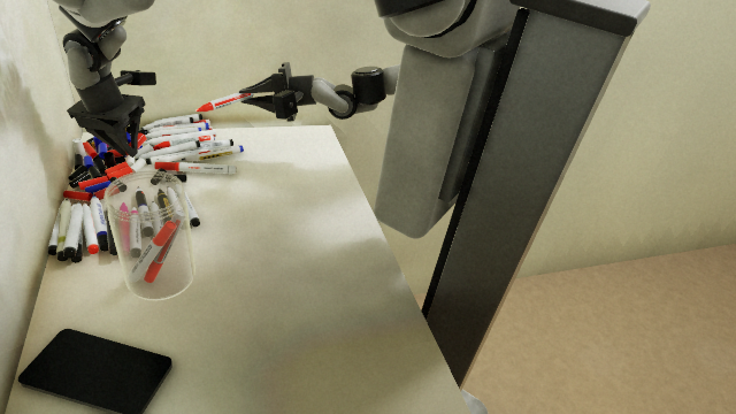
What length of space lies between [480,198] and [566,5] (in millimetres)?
258

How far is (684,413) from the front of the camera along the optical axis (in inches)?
60.02

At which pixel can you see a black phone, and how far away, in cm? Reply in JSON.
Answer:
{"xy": [130, 389], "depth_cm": 58.1}

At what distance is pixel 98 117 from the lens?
730 mm

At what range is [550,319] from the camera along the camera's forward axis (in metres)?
1.765

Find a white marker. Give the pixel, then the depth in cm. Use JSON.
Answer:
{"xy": [224, 152], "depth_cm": 100.6}

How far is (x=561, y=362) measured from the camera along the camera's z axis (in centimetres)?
161.5

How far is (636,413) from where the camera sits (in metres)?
1.500

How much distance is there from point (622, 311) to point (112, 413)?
184.8 cm

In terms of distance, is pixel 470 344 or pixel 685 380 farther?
pixel 685 380

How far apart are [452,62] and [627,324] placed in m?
1.665

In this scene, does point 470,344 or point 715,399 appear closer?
point 470,344

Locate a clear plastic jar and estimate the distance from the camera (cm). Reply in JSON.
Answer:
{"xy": [158, 244], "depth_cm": 63.1}

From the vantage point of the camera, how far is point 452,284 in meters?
0.739

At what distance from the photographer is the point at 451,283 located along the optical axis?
29.11 inches

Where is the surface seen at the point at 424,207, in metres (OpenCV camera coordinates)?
(0.080, 0.001, 0.660)

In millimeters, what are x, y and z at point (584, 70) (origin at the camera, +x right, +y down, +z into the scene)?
(228, -143, 492)

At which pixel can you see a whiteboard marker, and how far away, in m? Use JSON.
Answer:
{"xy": [96, 213], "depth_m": 0.801}

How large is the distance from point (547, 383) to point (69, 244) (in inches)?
56.51

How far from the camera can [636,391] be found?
156.5 centimetres
